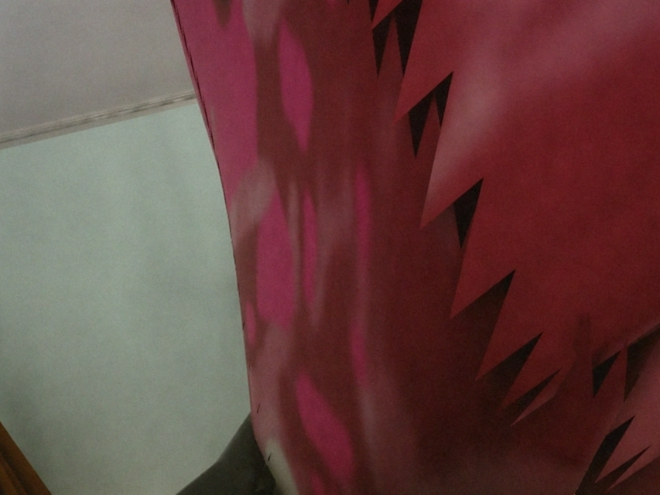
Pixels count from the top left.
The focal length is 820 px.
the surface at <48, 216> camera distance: 58 centimeters
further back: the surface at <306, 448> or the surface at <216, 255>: the surface at <216, 255>
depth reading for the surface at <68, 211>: 59 centimeters
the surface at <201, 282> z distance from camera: 52 centimeters
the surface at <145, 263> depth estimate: 54 centimeters
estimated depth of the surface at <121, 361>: 48 centimeters
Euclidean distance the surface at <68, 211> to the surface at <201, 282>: 13 centimeters
